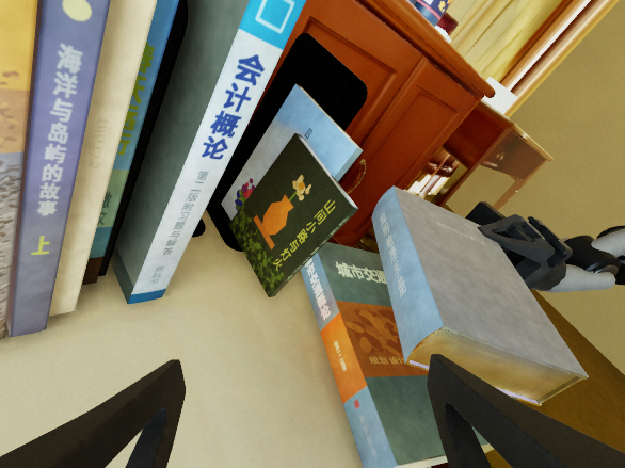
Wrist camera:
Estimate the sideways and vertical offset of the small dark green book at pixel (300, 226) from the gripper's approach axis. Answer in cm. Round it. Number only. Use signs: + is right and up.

(-1, -2)

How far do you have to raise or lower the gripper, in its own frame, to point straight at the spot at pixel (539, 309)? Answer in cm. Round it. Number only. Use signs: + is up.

-8

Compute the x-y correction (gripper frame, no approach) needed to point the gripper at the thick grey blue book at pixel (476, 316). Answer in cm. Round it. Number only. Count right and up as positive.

(12, -6)

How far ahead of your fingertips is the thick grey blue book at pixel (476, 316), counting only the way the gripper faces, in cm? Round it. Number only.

11

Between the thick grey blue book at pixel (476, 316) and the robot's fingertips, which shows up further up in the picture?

the thick grey blue book at pixel (476, 316)

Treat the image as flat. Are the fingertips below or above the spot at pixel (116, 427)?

above

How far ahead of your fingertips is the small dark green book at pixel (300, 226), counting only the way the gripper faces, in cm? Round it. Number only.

21

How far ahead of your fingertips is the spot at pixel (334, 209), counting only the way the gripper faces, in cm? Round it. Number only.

19

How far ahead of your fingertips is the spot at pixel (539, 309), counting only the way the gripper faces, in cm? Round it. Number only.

16

